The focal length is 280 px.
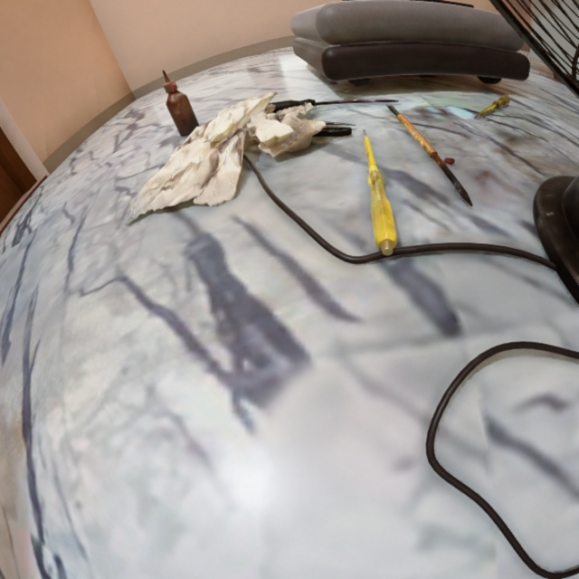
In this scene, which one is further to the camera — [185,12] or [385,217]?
[185,12]

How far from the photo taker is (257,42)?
123.9cm

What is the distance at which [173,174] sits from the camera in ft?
1.11

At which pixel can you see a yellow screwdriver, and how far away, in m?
(385, 241), 0.193 m

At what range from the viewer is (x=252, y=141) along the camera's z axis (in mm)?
376

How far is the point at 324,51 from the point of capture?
1.178ft

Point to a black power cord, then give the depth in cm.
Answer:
(574, 355), 11.1 cm

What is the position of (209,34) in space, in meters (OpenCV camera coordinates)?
(-0.483, -1.536, 1.170)

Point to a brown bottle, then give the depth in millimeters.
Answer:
(190,122), 466 millimeters

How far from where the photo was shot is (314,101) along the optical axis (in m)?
0.40

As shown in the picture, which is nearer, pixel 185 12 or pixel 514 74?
pixel 514 74

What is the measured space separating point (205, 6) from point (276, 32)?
0.47 metres

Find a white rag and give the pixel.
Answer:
(194,165)

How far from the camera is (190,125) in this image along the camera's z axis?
1.542 ft

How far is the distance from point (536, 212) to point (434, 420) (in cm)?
21.3

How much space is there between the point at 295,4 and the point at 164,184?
1.66m

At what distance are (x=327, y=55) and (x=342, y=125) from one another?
0.16 meters

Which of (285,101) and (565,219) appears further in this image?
(285,101)

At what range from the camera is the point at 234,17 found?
109.1 cm

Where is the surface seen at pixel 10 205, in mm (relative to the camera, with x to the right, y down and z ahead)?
(-1255, -376, 789)

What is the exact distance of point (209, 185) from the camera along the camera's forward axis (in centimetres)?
29.7
